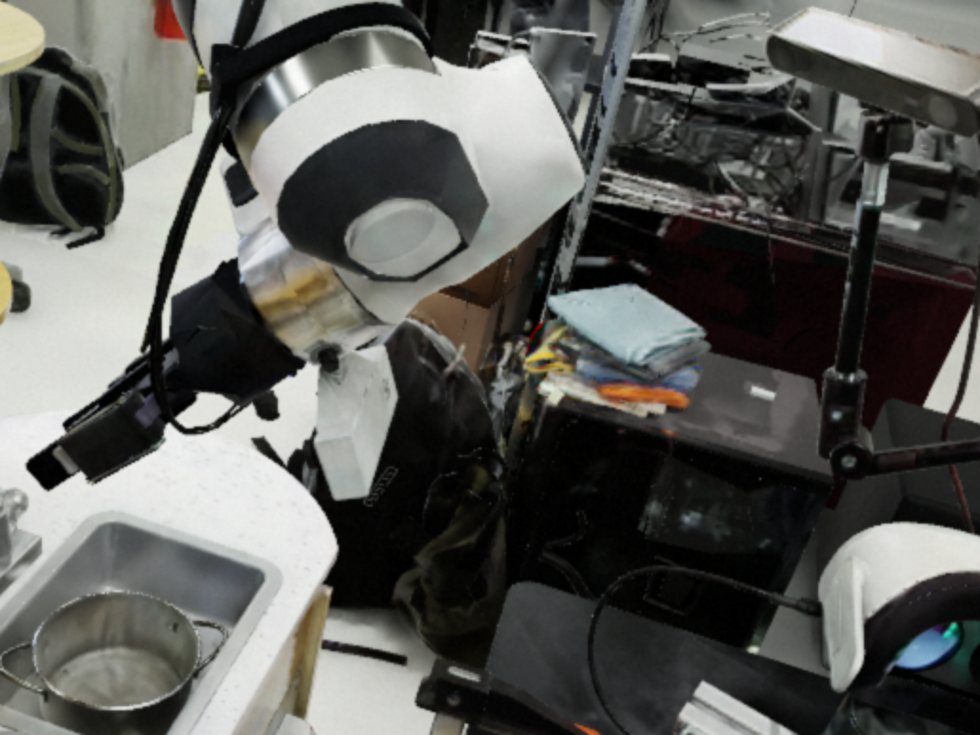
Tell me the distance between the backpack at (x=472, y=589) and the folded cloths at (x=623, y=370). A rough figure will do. 0.4 meters
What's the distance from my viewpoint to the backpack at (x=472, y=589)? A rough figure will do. 1.6 meters
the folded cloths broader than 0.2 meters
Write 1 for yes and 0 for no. 1
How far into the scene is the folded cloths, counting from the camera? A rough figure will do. 1.6 meters
